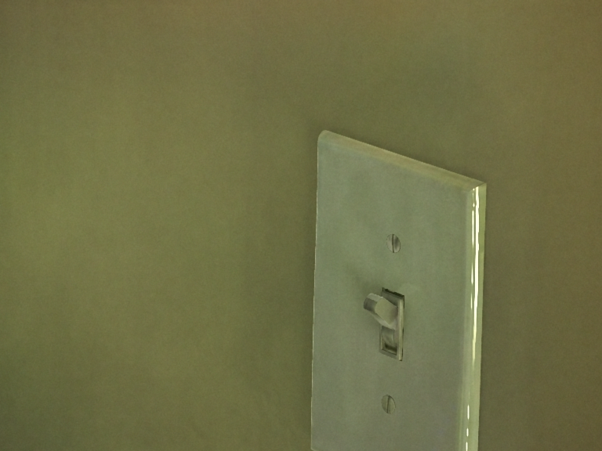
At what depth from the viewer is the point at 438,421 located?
3.430 feet

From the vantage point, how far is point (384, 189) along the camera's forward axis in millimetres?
1042

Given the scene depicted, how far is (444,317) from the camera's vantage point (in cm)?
103.2

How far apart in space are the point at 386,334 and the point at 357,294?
2.0 cm

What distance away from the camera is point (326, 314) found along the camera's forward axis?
1.077 meters

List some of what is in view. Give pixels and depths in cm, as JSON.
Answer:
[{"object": "light switch toggle", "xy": [375, 302], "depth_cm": 104.4}, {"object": "light switch plate", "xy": [412, 400], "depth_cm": 105.5}]

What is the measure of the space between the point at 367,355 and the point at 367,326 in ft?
0.037

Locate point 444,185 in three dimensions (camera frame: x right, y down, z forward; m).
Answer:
(0.049, -0.014, 1.018)

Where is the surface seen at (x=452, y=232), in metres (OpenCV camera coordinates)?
(0.052, 0.003, 1.020)

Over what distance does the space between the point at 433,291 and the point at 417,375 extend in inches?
1.35

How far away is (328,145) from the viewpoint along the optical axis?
105.7cm

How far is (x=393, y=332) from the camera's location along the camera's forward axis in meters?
1.053

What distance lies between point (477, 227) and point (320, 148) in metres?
0.076

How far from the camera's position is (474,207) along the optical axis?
3.318 ft

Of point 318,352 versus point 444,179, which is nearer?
point 444,179

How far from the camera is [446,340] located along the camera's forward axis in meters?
1.034
